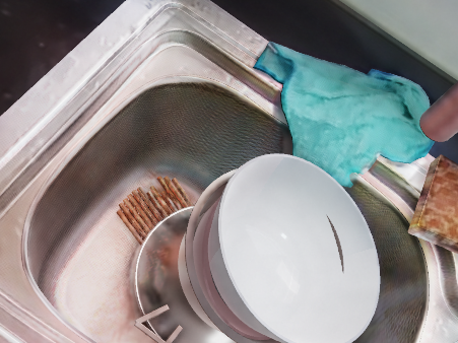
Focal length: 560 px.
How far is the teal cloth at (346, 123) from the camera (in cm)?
60.7
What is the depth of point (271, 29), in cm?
62.9
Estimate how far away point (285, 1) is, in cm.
65.0
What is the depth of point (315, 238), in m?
0.621
